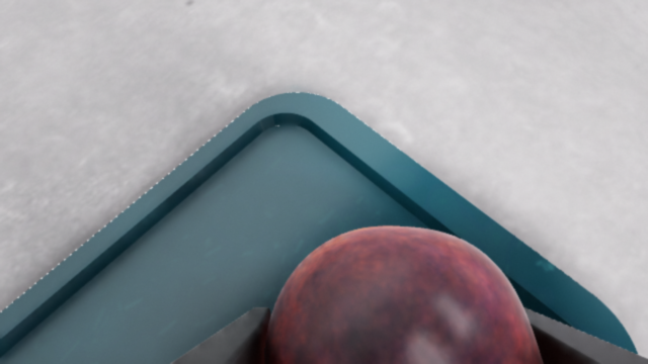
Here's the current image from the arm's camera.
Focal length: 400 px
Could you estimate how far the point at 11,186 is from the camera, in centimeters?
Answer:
16.4 cm
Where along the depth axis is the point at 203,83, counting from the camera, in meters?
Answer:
0.185 m
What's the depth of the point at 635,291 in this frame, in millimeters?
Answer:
141 mm
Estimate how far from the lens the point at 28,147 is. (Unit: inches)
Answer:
6.8 in
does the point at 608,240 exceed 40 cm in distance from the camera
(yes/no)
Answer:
no
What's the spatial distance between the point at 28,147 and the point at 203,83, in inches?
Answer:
3.1 in
